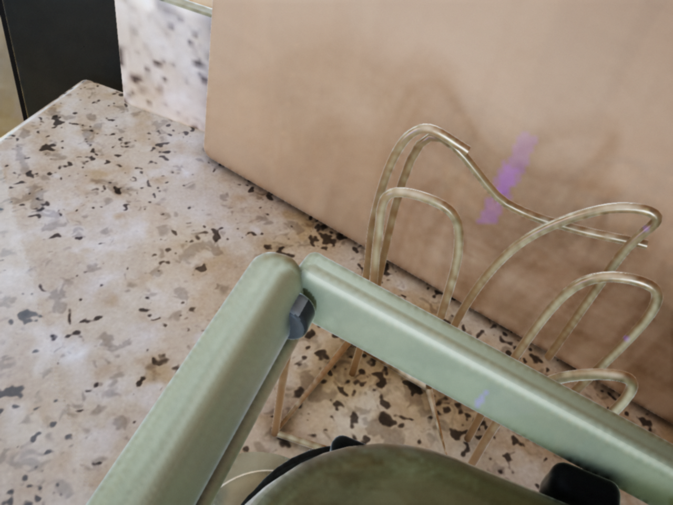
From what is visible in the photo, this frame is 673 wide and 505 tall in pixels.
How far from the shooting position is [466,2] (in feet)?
1.01

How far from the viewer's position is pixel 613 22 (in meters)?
0.28

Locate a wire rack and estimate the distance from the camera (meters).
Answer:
(376, 272), 0.296 meters

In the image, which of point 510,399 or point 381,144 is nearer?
point 510,399

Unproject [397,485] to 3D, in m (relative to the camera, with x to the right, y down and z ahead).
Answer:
(0.015, 0.059, 0.167)

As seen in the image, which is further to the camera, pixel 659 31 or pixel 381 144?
pixel 381 144

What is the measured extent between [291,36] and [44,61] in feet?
0.91

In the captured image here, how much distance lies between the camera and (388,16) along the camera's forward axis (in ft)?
1.10

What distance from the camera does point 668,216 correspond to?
0.31 meters

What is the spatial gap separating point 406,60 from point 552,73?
0.248 ft

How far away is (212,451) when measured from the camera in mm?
144

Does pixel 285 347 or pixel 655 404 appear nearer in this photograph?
pixel 285 347

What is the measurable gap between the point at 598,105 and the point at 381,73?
4.43 inches

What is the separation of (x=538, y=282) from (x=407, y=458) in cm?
21.2

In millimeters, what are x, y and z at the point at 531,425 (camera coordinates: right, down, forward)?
(55, 49, 186)

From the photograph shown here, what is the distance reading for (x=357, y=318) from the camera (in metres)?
0.18

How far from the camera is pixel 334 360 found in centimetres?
35.5

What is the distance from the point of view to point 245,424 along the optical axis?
165 mm
